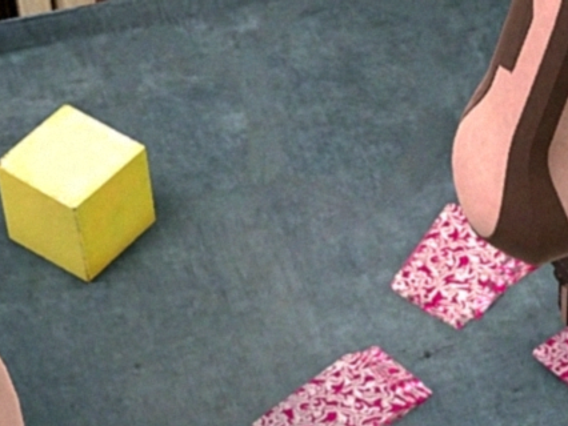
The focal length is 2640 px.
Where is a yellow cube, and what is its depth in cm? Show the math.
Position in the image: (103, 200)
Edges: (26, 137), (127, 246)
Size in the image = √((127 - 26)² + (246 - 137)²) = 149 px
True size ≈ 9.8 cm
Distance = focal length · true size / size in the image = 2640 · 9.8 / 149 = 173.6 cm
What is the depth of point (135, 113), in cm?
184.4
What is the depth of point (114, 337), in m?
1.71
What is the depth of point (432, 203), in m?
1.79
